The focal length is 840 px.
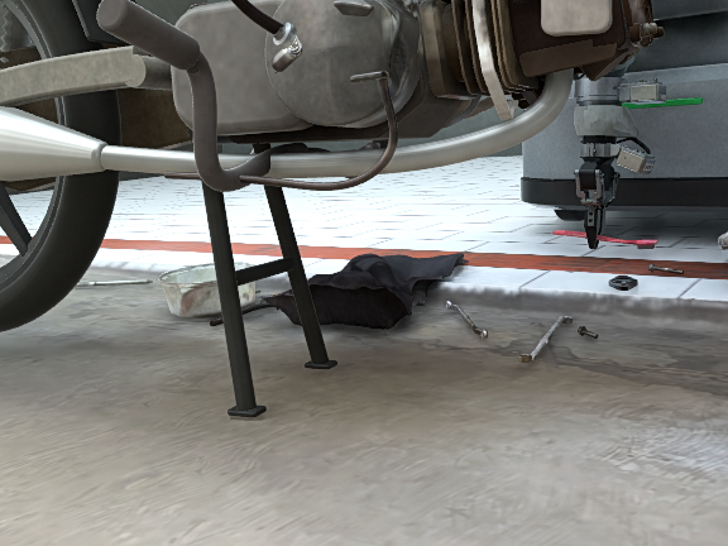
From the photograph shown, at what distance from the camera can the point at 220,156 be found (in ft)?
2.701

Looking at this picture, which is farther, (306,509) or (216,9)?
(216,9)

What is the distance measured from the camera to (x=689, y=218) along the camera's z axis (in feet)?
5.362

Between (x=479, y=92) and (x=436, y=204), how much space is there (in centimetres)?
141.8

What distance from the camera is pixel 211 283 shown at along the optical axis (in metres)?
1.263

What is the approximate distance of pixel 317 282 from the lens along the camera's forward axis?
1141 mm

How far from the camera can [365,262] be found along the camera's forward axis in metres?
1.195

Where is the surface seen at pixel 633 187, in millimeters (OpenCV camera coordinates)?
(436, -138, 1373)

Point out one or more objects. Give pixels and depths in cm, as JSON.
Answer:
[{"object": "dark cloth rag", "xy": [402, 286], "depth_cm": 121.4}, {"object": "black cable", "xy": [257, 18], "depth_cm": 59.4}, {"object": "silver ring wrench", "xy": [551, 331], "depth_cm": 103.1}]

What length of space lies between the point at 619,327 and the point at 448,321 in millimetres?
225

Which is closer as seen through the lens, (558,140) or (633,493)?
(633,493)

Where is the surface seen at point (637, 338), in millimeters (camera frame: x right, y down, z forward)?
(326, 78, 1013)

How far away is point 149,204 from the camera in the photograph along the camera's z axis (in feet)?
9.547

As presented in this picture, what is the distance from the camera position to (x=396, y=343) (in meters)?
1.077

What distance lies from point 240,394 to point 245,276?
0.401 feet

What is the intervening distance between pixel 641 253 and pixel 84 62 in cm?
86.3

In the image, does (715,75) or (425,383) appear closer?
(425,383)

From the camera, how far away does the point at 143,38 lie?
2.026 feet
